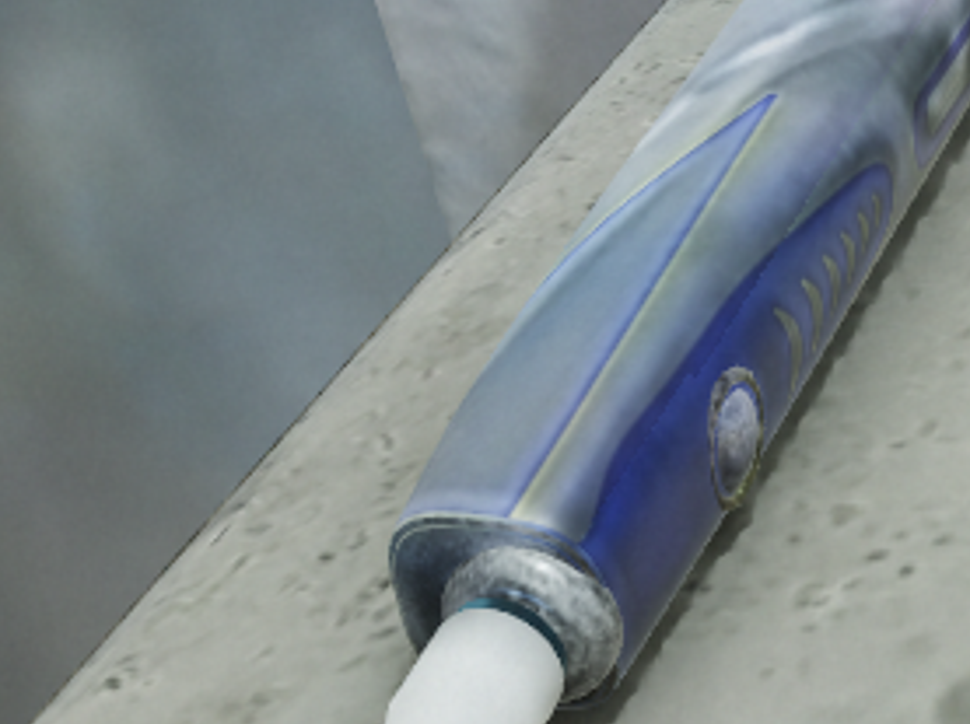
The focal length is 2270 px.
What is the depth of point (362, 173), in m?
0.830
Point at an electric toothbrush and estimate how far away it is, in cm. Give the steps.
Pixel: (621, 334)
Edges: (603, 193), (826, 342)
Apparent size = sqrt((826 - 603)^2 + (342 - 193)^2) = 268 px
True size: about 2.8 cm
Distance = focal length * true size / apparent size = 2270 * 2.8 / 268 = 23.7 cm
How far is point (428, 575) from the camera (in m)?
0.201
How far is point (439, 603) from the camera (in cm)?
20.2
